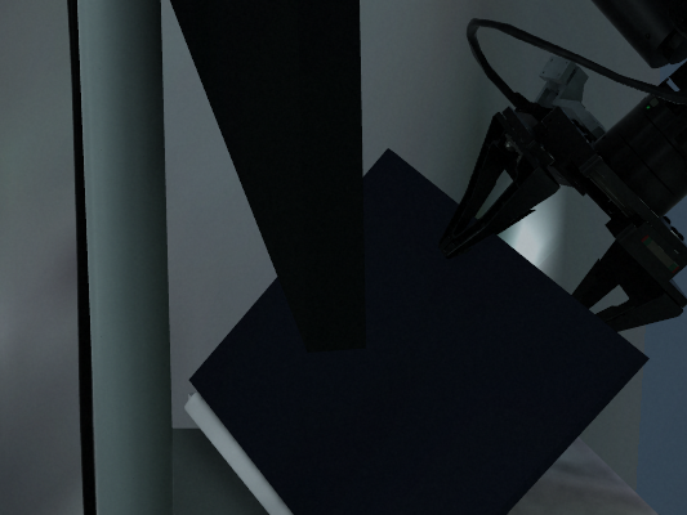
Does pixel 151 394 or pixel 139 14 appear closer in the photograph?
pixel 139 14

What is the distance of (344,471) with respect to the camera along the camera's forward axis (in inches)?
60.53

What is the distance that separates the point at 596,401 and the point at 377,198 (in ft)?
0.85

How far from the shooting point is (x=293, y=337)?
5.337 feet

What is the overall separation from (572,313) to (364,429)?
14.9cm

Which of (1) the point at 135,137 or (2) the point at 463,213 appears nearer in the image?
(1) the point at 135,137

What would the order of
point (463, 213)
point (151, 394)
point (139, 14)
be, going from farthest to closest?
point (463, 213) > point (151, 394) > point (139, 14)

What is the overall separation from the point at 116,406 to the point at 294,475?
14.6cm

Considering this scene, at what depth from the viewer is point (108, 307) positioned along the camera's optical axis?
1437 millimetres

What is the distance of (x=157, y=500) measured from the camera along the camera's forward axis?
1.49 meters

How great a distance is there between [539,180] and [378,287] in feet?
0.43

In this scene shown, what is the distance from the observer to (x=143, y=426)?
1468 millimetres

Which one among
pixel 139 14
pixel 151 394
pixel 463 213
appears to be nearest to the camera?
pixel 139 14

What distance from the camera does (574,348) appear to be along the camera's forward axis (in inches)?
57.19

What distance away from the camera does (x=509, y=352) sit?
4.878 ft

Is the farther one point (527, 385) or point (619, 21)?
point (619, 21)

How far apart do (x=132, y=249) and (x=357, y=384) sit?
0.656ft

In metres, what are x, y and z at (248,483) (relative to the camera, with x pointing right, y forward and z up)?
(-0.055, 1.594, -0.130)

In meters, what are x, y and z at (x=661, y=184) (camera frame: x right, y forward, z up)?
(0.177, 1.548, 0.041)

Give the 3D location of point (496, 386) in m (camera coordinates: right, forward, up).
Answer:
(0.082, 1.481, -0.069)

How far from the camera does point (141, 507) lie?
1.49m

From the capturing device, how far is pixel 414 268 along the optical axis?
5.175 feet

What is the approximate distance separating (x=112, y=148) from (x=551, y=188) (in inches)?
10.28
